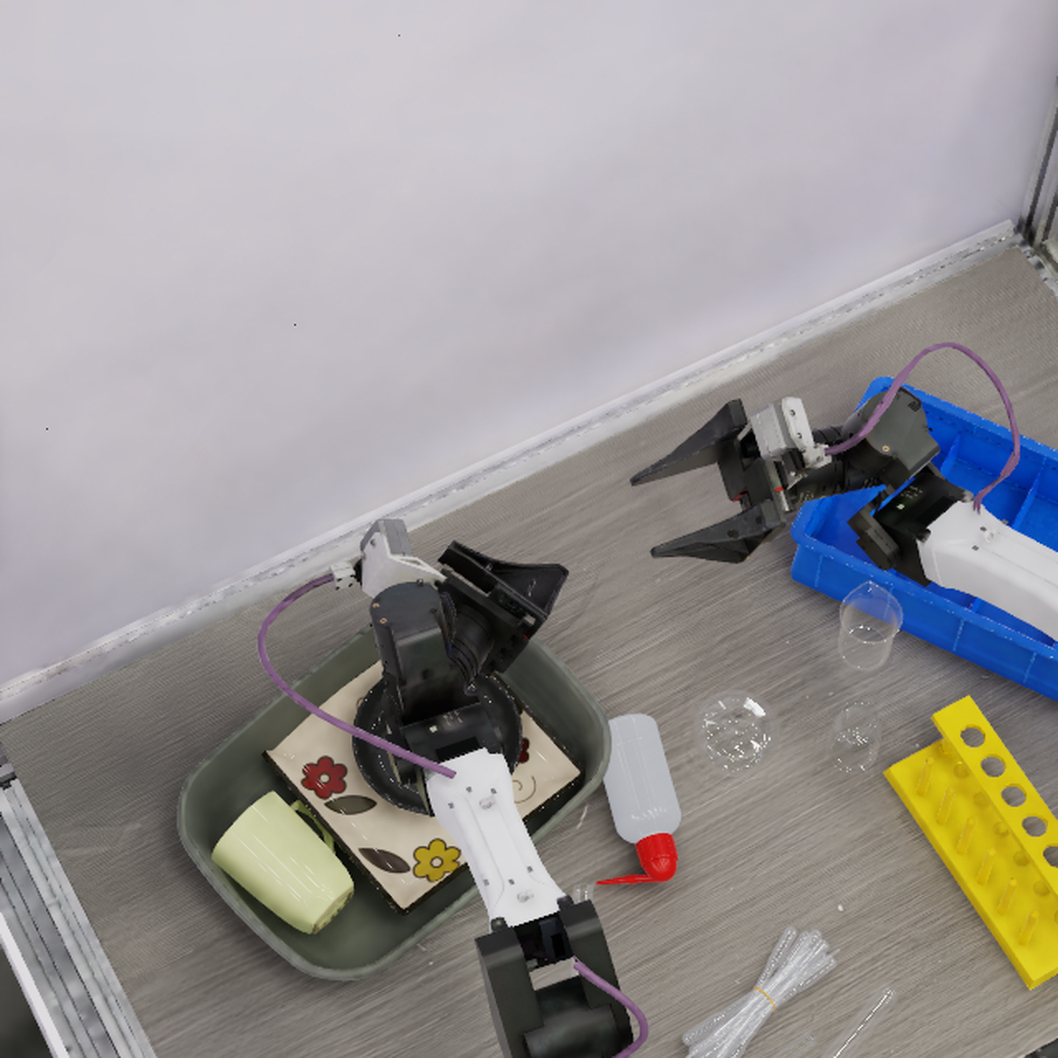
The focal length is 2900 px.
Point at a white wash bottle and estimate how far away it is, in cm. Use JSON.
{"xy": [647, 774], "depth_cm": 254.8}
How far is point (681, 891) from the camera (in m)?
2.558
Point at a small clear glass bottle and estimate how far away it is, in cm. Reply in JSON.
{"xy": [858, 734], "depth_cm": 255.3}
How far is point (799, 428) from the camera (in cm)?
230.6
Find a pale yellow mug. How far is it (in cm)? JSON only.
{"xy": [262, 842], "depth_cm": 248.6}
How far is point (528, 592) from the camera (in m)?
2.388
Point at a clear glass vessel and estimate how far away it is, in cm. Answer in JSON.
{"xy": [875, 635], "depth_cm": 267.4}
